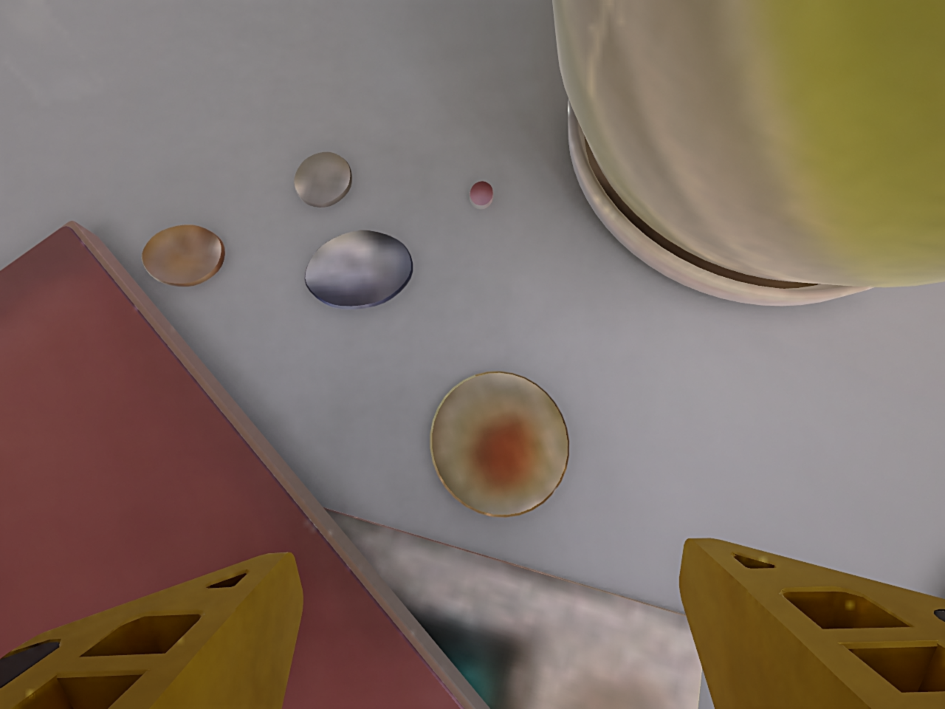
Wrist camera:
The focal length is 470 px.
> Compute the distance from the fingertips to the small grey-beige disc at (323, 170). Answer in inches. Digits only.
6.1
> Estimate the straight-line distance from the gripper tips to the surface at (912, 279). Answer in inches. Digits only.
4.6
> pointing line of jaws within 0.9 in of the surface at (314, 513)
No.
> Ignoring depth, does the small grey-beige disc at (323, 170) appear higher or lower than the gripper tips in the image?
Higher.
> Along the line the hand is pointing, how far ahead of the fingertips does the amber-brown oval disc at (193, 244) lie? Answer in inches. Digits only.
4.2
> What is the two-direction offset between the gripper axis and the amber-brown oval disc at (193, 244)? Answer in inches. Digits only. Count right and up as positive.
(-4.2, 1.7)
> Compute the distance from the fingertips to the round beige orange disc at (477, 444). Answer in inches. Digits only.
2.5
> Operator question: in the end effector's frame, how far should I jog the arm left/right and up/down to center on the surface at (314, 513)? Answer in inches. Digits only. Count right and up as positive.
(-1.9, -0.9)
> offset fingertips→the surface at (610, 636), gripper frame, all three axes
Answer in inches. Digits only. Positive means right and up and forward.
(1.5, -2.3, 1.1)
